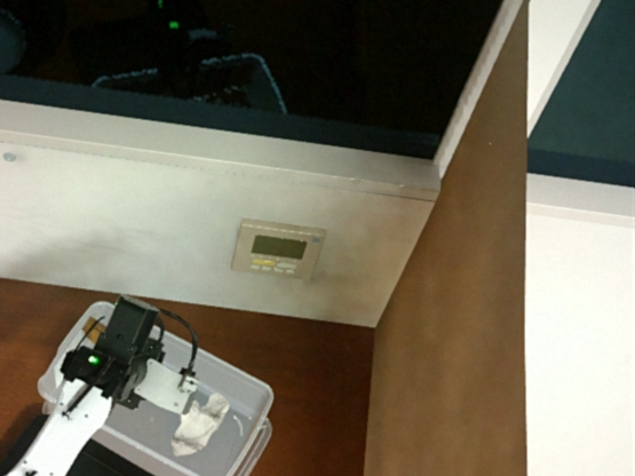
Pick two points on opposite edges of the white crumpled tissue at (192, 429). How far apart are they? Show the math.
Real span: about 11.6 cm
Opposite edges: (175, 455), (218, 393)
Apparent span = sqrt((218 - 175)^2 + (455 - 393)^2) = 75 px
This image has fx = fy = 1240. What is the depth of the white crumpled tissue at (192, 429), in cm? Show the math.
Distance from the camera = focal length * real span / apparent span = 1240 * 11.6 / 75 = 191.8 cm
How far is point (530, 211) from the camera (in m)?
1.747
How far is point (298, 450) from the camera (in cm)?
191.7
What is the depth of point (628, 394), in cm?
216.7
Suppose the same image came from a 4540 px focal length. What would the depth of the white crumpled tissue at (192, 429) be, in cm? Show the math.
Distance from the camera = focal length * real span / apparent span = 4540 * 11.6 / 75 = 702.2 cm
